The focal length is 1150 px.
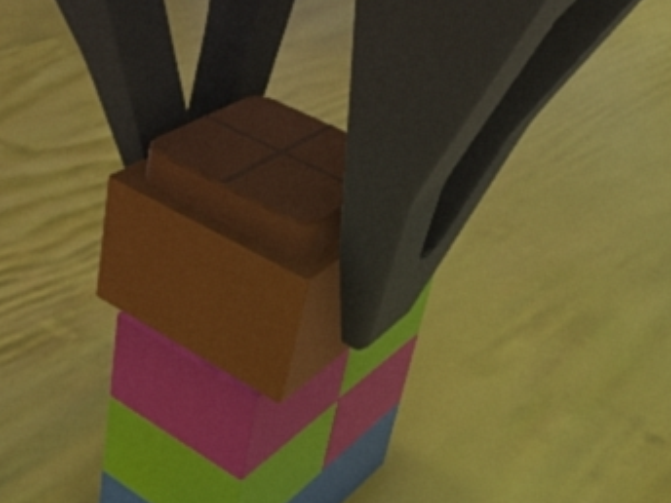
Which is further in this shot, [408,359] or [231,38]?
[408,359]

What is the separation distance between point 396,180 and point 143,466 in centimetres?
11.2

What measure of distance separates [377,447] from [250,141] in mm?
124

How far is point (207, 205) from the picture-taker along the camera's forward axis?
14.4cm

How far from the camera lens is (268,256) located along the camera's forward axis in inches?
5.48

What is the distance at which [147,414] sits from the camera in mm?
210

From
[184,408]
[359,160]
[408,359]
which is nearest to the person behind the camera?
[359,160]

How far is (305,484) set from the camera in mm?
231

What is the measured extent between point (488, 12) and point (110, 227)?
68mm

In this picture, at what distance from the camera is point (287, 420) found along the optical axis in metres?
0.208

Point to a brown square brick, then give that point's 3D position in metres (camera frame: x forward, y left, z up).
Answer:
[201,256], at (0.144, 0.017, -0.001)

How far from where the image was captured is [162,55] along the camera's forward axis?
5.82 inches

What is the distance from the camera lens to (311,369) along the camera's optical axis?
0.151 metres

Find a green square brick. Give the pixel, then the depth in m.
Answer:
(180, 488), 0.212 m

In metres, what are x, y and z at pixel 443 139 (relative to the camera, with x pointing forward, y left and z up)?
(0.117, -0.011, 0.011)

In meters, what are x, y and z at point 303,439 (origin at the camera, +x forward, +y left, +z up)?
(0.219, 0.006, -0.036)

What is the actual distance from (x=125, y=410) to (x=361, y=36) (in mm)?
120

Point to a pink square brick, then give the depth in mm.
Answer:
(367, 398), 240 mm

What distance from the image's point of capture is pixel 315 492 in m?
0.238

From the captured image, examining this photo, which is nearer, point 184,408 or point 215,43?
point 215,43
